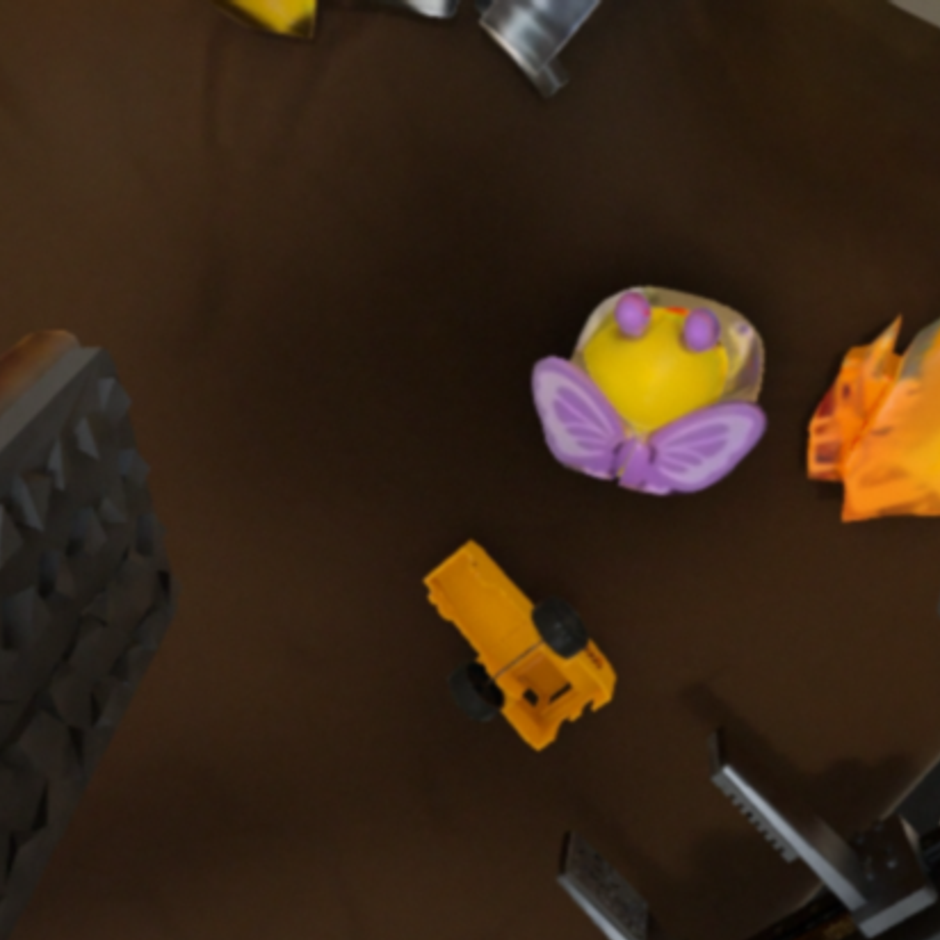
Measure the width of the butterfly toy @ <685, 423> from the image. (Unit: metres) Digits only.
0.065
Where along the depth axis is the butterfly toy @ <685, 423>, counting from the camera in metres? Digits only.
0.248
Please report the distance between the lens and the yellow toy truck @ <528, 642>. (Unit: metres) Digits only.
0.313
